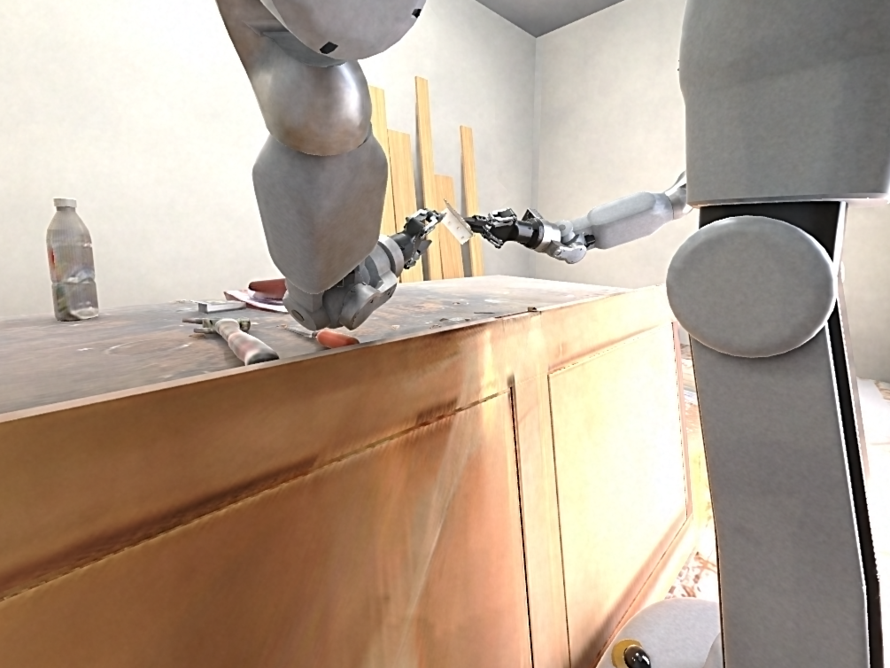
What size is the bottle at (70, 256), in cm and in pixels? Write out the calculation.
Physical size ≈ 20.9 cm
Edges: (65, 206), (77, 320)
Apparent size = √((77 − 65)² + (320 − 206)²) = 115 px
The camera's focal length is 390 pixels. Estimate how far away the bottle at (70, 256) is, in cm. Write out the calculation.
Distance = focal length × physical size ÷ apparent size = 390 × 20.9 ÷ 115 = 70.9 cm
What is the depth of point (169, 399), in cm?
32.4
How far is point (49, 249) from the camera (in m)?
0.69
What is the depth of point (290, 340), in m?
0.61
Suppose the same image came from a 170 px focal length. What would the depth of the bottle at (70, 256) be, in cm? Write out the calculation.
Distance = focal length × physical size ÷ apparent size = 170 × 20.9 ÷ 115 = 30.9 cm
